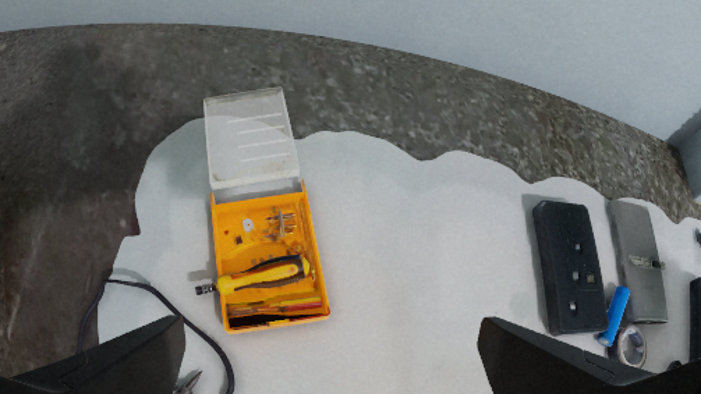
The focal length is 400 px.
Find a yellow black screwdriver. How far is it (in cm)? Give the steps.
Pixel: (279, 270)
Endpoints: (197, 295), (309, 263)
Size in the image = √((309 - 197)² + (295 - 263)²) = 116 px
Real size ≈ 9.4 cm
Distance from the camera = focal length · real size / size in the image = 400 · 9.4 / 116 = 32.4 cm
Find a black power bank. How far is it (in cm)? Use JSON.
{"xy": [581, 272], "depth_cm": 33.4}
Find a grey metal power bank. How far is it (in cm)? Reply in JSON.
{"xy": [641, 234], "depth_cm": 36.4}
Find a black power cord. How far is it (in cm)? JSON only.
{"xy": [81, 336], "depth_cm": 31.5}
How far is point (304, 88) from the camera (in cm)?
42.9
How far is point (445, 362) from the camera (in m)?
0.323
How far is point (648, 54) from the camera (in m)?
0.333
